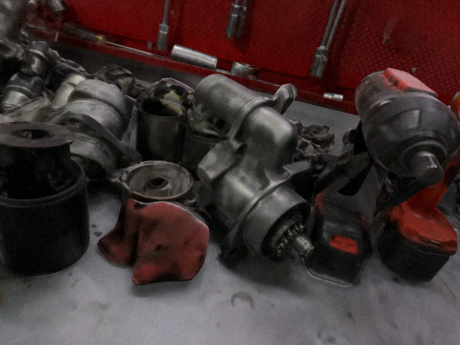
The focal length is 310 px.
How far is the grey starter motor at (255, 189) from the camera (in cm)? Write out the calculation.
Real size ~ 17.8 cm
Opposite edges: (250, 89), (259, 253)
Size in the image = sqrt((259 - 250)**2 + (253 - 89)**2) = 164 px
Depth = focal length * real size / size in the image = 310 * 17.8 / 164 = 33.6 cm
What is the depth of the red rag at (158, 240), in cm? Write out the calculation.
Real size ~ 8.5 cm
Opposite edges: (133, 281), (179, 206)
Size in the image = sqrt((179 - 133)**2 + (281 - 206)**2) = 88 px
Depth = focal length * real size / size in the image = 310 * 8.5 / 88 = 29.9 cm
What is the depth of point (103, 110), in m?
0.397
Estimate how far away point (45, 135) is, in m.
0.272
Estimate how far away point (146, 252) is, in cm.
29.2
